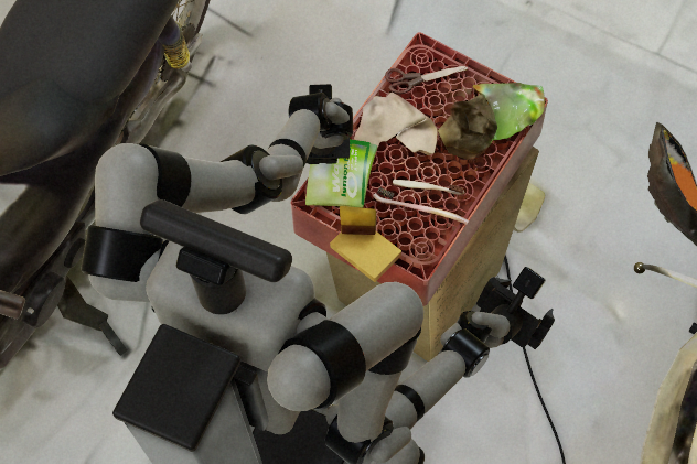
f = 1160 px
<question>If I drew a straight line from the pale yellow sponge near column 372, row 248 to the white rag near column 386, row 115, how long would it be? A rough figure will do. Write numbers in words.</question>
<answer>twenty-eight centimetres</answer>
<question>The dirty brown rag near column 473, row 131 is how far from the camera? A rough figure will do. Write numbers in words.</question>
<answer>two hundred nineteen centimetres</answer>
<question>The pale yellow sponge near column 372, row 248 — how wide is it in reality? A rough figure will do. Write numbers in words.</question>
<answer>ten centimetres</answer>
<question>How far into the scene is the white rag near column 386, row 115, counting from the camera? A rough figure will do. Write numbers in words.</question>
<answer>two hundred twenty-four centimetres</answer>
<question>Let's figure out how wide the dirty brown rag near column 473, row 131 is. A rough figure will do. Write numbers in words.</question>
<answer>eleven centimetres</answer>
